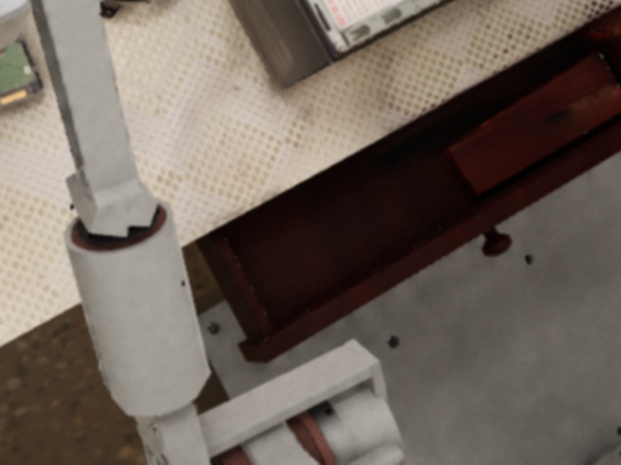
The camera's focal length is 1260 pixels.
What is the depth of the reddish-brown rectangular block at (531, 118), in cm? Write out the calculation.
Real span ≈ 5.2 cm
Edges: (520, 99), (551, 152)
Apparent span = √((551 - 520)² + (152 - 99)²) = 61 px
Distance = focal length × real span / apparent span = 1260 × 5.2 / 61 = 107.4 cm
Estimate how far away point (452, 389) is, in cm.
136.0
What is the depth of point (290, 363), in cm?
131.3
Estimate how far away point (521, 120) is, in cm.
106.0
